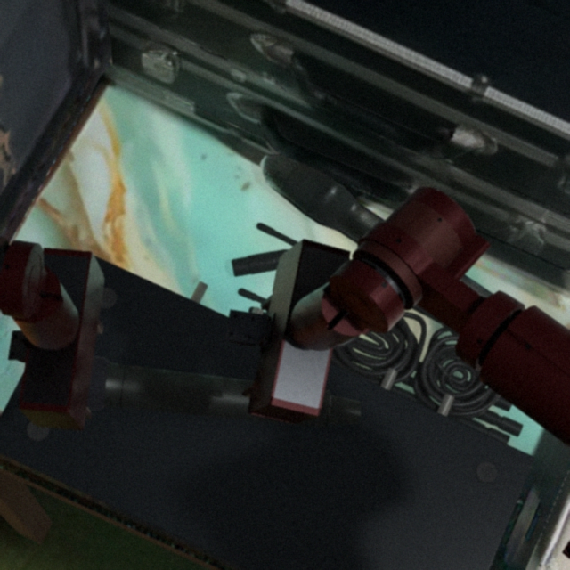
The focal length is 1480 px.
Operator: Compute the depth of the black antenna at (490, 419) in camera coordinates.
Robot: Somewhere near 152 cm.
Operator: What's the as-the-crow-flies distance from the black antenna at (490, 419) to the open silver edged case at (548, 547)?
Robot: I get 15 cm.
Operator: Taking depth into account, what's the distance between point (443, 159) and point (289, 564)?
Robot: It's about 42 cm.
Operator: Tell me the distance from the viewpoint to point (338, 432).
Robot: 147 cm from the camera.
Operator: How far would I have to move to get from point (354, 97) to point (338, 432) in a straight line?
Robot: Straight line: 33 cm.
Operator: What depth would a depth sensor at the camera report for the open silver edged case at (548, 547)?
Robot: Estimated at 143 cm.
Operator: Is point (432, 13) less than 58 cm from the camera? Answer yes or no.
Robot: no
